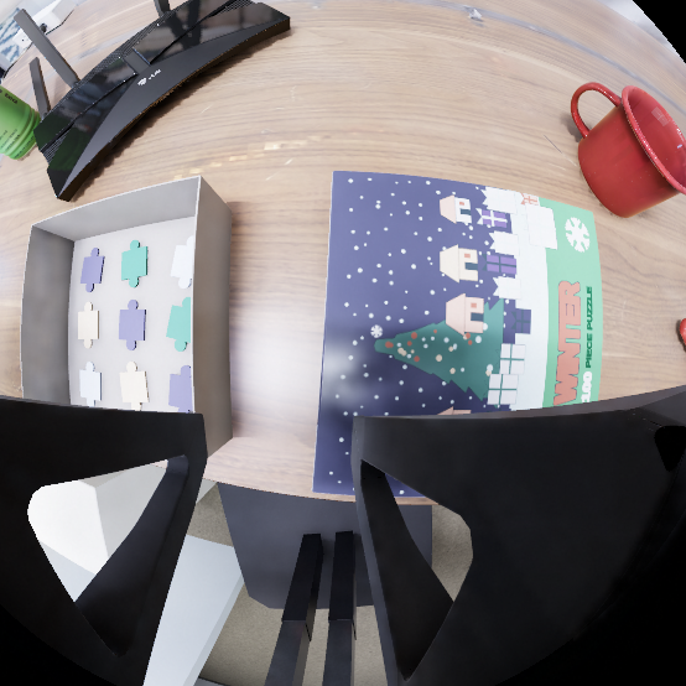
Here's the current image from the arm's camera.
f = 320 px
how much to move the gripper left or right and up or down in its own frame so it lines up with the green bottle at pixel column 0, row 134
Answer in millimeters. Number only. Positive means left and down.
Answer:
[+337, -235]
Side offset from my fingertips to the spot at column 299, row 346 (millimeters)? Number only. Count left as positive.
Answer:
-3
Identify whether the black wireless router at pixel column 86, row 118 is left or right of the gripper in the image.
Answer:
left
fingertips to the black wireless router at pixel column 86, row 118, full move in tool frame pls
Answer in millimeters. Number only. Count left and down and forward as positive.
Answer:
[+193, -207, +141]
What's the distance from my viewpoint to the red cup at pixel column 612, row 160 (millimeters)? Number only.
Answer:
131
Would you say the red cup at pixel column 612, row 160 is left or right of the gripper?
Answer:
right
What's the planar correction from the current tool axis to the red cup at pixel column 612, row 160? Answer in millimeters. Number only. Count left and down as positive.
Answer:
[-231, -146]
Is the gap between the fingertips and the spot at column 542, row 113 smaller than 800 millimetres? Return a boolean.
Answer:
true
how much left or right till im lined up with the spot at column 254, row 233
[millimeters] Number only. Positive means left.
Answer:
+26
